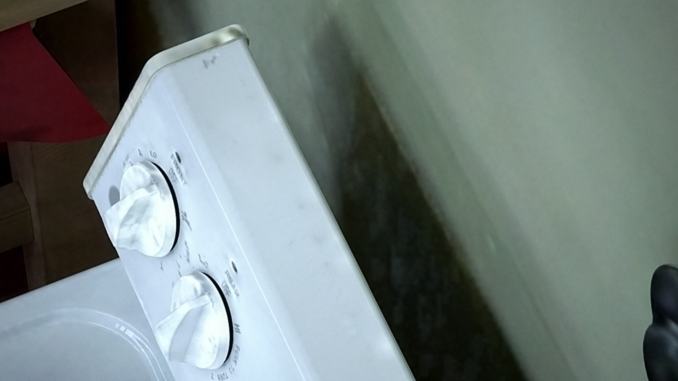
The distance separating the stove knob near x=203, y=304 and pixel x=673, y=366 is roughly 0.32 m.
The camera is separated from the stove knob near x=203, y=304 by 1.16 m.
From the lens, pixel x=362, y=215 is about 1.42 m away.
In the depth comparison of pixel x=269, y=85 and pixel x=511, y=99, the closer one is pixel x=511, y=99.
